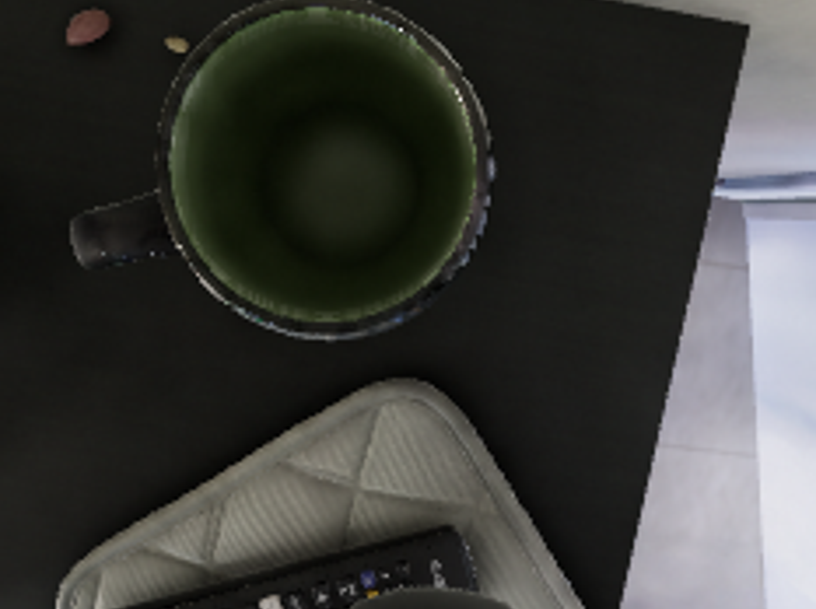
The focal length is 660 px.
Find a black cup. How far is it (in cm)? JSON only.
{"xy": [302, 159], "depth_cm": 27.2}
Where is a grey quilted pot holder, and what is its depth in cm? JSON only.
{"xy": [379, 435], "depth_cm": 28.8}
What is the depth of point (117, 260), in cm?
19.7
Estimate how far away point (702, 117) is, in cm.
28.3
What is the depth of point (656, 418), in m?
0.307
